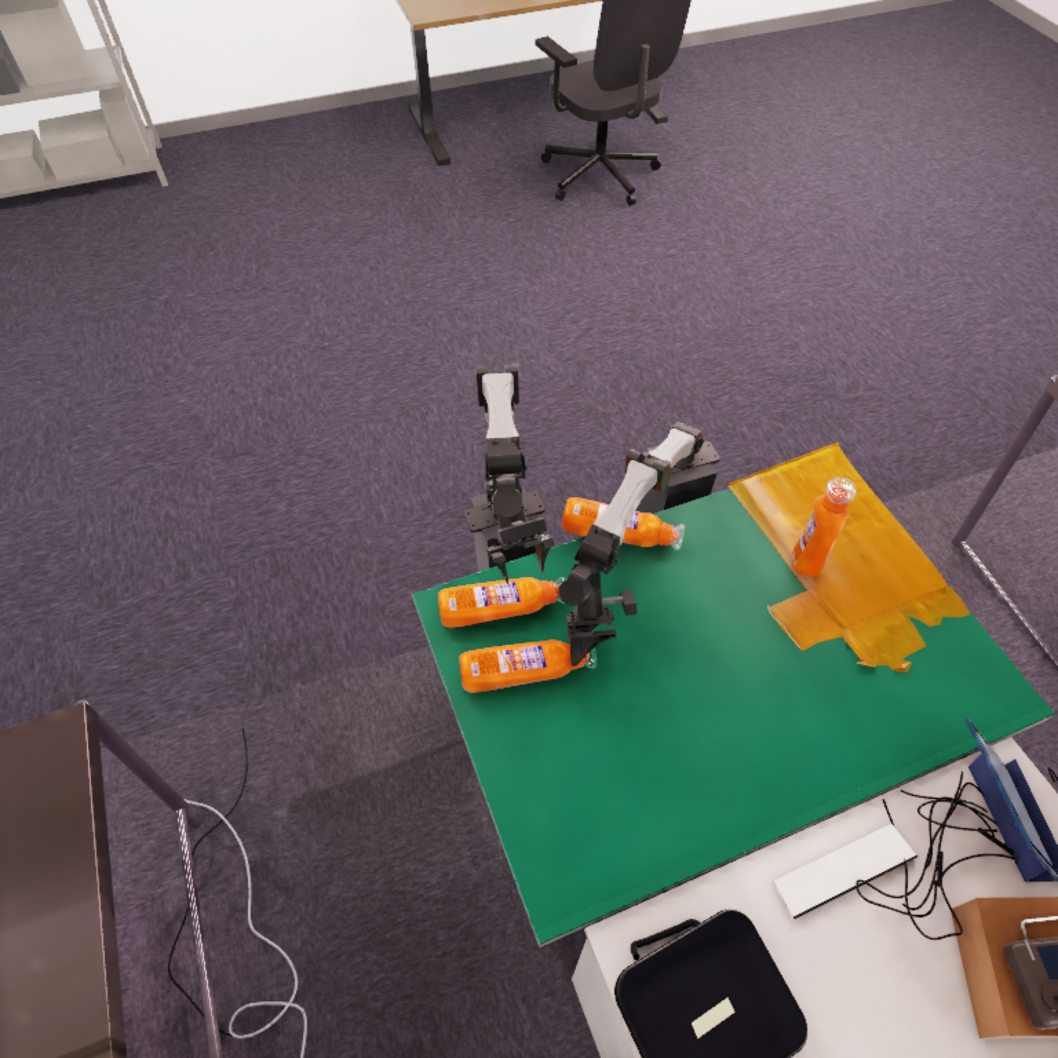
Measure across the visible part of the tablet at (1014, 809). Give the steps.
True span ≈ 33.1 cm
Opposite edges: (971, 720), (1050, 881)
Span in the image = √((1050 - 971)² + (881 - 720)²) = 179 px
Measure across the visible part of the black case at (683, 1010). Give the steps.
True span ≈ 27.4 cm
Opposite edges: (630, 1033), (779, 972)
Span in the image = √((779 - 630)² + (1033 - 972)²) = 161 px
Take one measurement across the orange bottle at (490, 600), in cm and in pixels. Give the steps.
True span ≈ 26.7 cm
Opposite edges: (439, 609), (554, 590)
Span in the image = √((554 - 439)² + (609 - 590)²) = 117 px
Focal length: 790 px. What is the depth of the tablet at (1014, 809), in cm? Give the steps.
Depth = focal length × true span / span in the image = 790 × 33.1 / 179 = 146.1 cm
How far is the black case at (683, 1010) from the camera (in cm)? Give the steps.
Depth = focal length × true span / span in the image = 790 × 27.4 / 161 = 134.4 cm
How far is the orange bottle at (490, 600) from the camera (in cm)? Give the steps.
Depth = focal length × true span / span in the image = 790 × 26.7 / 117 = 180.3 cm
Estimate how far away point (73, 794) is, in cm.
157.6
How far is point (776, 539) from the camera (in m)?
1.96
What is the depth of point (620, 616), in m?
1.84
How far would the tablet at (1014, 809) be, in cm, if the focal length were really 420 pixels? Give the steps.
Depth = focal length × true span / span in the image = 420 × 33.1 / 179 = 77.7 cm
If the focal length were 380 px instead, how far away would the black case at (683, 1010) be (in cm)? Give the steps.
Depth = focal length × true span / span in the image = 380 × 27.4 / 161 = 64.7 cm
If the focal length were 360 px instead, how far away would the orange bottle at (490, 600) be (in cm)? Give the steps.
Depth = focal length × true span / span in the image = 360 × 26.7 / 117 = 82.2 cm
